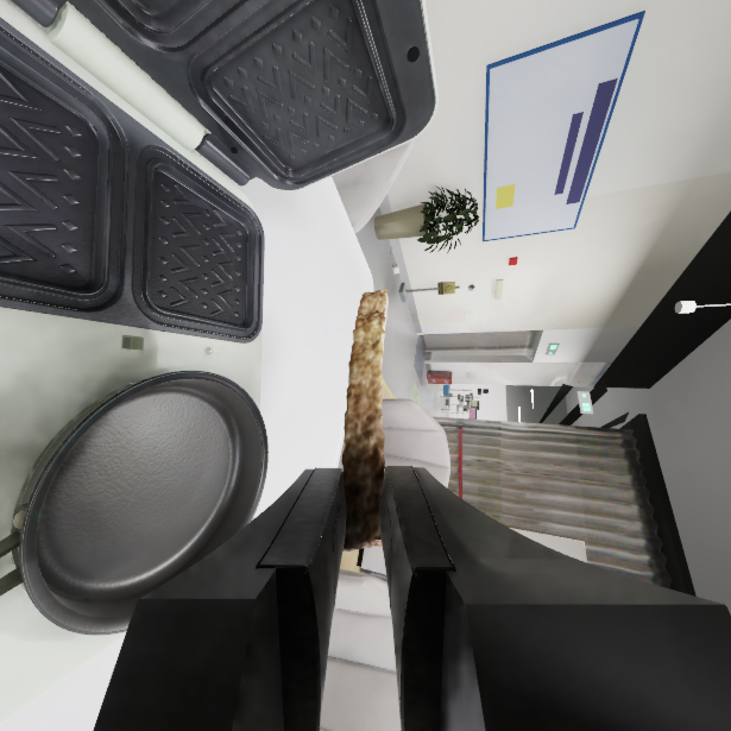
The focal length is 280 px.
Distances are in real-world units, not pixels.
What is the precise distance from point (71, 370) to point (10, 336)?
0.028 meters

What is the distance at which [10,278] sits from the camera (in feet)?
0.458

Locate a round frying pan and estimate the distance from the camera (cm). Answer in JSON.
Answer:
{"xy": [137, 472], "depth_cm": 19.9}

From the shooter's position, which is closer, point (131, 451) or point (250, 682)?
point (250, 682)

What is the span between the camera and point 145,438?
20.4 cm

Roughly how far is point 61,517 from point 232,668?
0.211 m

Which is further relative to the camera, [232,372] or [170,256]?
[232,372]

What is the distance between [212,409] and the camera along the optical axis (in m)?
0.256

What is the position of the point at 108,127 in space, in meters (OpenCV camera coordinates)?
(-0.158, -0.146, 0.180)

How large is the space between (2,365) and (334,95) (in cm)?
26.0

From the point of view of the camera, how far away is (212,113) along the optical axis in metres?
0.209

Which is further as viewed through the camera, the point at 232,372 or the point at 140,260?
the point at 232,372

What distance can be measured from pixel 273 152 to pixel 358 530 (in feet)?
0.985

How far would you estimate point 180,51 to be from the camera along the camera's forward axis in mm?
171

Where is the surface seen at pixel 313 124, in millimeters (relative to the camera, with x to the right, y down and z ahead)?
(-41, -193, 233)

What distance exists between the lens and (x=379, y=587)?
2.518 ft

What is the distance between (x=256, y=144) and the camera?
0.237m

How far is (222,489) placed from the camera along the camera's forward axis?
0.266 m
